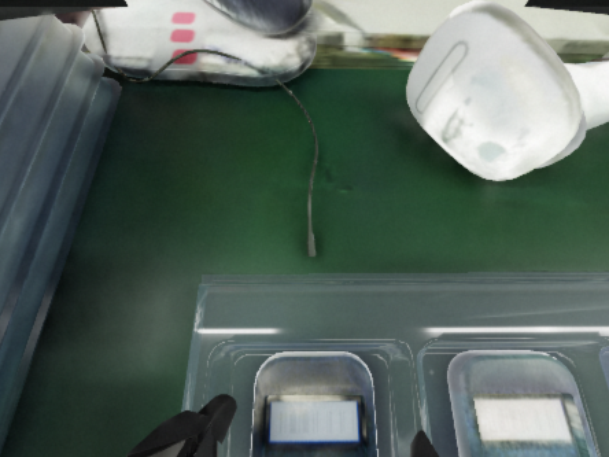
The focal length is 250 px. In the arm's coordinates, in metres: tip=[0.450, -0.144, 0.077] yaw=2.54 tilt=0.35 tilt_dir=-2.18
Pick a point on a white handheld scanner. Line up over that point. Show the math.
White handheld scanner: pixel (486, 52)
Where the gripper would land: (319, 440)
Error right in the picture ≈ 0.079 m
Error up in the picture ≈ 0.166 m
Picture right, in the arm's axes = (cos(yaw), sin(yaw)) = (cos(2.54), sin(2.54)) = (-0.824, 0.566)
Picture up, in the arm's axes = (-sin(yaw), cos(yaw)) = (-0.566, -0.824)
Move = error right * picture right + error up * picture up = 0.079 * (-0.824, 0.566) + 0.166 * (-0.566, -0.824) = (-0.159, -0.092) m
Goal = tip + move = (0.450, -0.144) + (-0.159, -0.092) = (0.291, -0.236) m
Length of the move = sqrt((-0.159)^2 + (-0.092)^2) = 0.184 m
Lined up before the move (within 0.02 m)? 0.184 >= 0.02, so no
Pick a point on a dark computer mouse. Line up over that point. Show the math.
Dark computer mouse: pixel (264, 2)
Where the gripper would land: (319, 440)
Error right in the picture ≈ -0.032 m
Error up in the picture ≈ 0.238 m
Picture right, in the arm's axes = (cos(yaw), sin(yaw)) = (cos(2.54), sin(2.54)) = (-0.824, 0.566)
Picture up, in the arm's axes = (-sin(yaw), cos(yaw)) = (-0.566, -0.824)
Move = error right * picture right + error up * picture up = -0.032 * (-0.824, 0.566) + 0.238 * (-0.566, -0.824) = (-0.108, -0.214) m
Goal = tip + move = (0.450, -0.144) + (-0.108, -0.214) = (0.342, -0.358) m
Length of the move = sqrt((-0.108)^2 + (-0.214)^2) = 0.240 m
Lined up before the move (within 0.02 m)? 0.240 >= 0.02, so no
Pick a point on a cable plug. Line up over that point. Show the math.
Cable plug: pixel (309, 238)
Where the gripper would land: (319, 440)
Error right in the picture ≈ -0.005 m
Error up in the picture ≈ 0.091 m
Picture right, in the arm's axes = (cos(yaw), sin(yaw)) = (cos(2.54), sin(2.54)) = (-0.824, 0.566)
Picture up, in the arm's axes = (-sin(yaw), cos(yaw)) = (-0.566, -0.824)
Move = error right * picture right + error up * picture up = -0.005 * (-0.824, 0.566) + 0.091 * (-0.566, -0.824) = (-0.047, -0.078) m
Goal = tip + move = (0.450, -0.144) + (-0.047, -0.078) = (0.403, -0.222) m
Length of the move = sqrt((-0.047)^2 + (-0.078)^2) = 0.091 m
Lined up before the move (within 0.02 m)? 0.091 >= 0.02, so no
